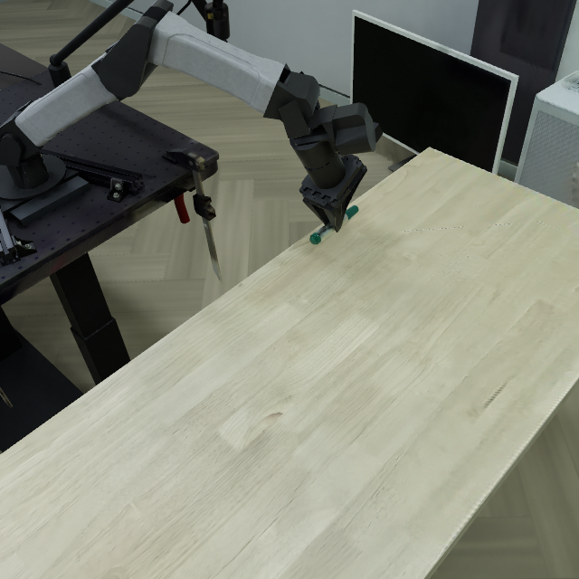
(1) what depth is the spot at (285, 571) at
[A] 71 cm
[B] 38 cm
[C] 130 cm
Solution: [A] 71 cm
(2) From the camera's viewpoint, is the spot at (400, 272) closer in than the spot at (502, 14)?
[A] No
[B] Yes
Solution: [B] Yes
(3) Tell me the distance from the camera to the spot at (80, 220).
[A] 35 cm
[B] 108 cm
[C] 61 cm
Solution: [B] 108 cm
(4) Depth estimate for the spot at (13, 458), please.
[A] 50 cm
[B] 83 cm
Solution: [B] 83 cm
(5) Depth estimate for the spot at (532, 151), please.
[A] 190 cm
[B] 93 cm
Solution: [A] 190 cm
